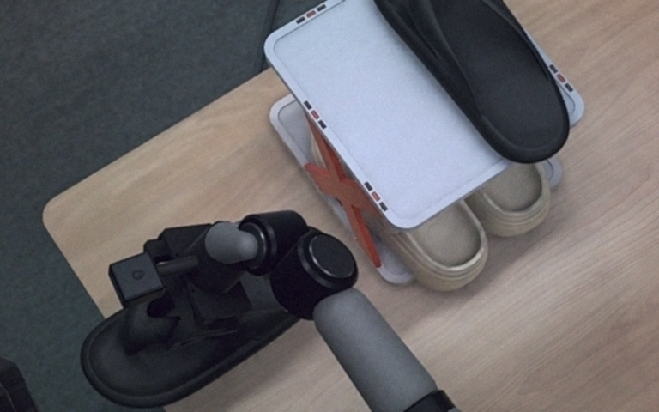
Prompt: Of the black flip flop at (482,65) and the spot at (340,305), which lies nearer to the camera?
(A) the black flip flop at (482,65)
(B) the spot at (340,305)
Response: (B)

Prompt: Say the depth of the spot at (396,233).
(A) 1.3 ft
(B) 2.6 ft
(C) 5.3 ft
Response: (C)

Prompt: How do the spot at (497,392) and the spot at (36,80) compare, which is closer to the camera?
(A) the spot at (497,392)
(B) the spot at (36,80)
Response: (A)

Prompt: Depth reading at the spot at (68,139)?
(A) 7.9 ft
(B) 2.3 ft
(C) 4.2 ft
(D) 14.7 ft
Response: (A)

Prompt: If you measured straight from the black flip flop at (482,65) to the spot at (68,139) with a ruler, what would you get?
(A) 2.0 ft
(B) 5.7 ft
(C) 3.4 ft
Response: (C)

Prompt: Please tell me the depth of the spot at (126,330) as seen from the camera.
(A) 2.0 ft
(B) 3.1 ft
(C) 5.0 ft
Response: (C)

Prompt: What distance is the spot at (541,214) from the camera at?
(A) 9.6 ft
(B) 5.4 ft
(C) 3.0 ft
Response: (B)

